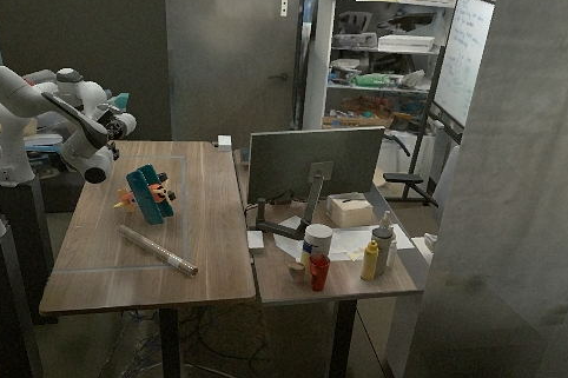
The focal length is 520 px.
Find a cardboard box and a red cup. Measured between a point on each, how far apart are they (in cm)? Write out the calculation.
Cardboard box: pixel (352, 218), depth ≈ 251.0 cm
Red cup: pixel (317, 274), depth ≈ 203.3 cm
Gap across the image ≈ 26.1 cm
Depth gap = 251.0 - 203.3 = 47.7 cm
Straight-line distance = sqrt(gap across the image^2 + depth gap^2) = sqrt(26.1^2 + 47.7^2) = 54.4 cm
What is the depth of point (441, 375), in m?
2.415
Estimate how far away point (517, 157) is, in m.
1.884
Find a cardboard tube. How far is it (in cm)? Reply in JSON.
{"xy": [147, 245], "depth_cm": 211.4}
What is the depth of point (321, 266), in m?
2.015
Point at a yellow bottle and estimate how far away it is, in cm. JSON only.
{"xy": [367, 260], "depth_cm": 211.1}
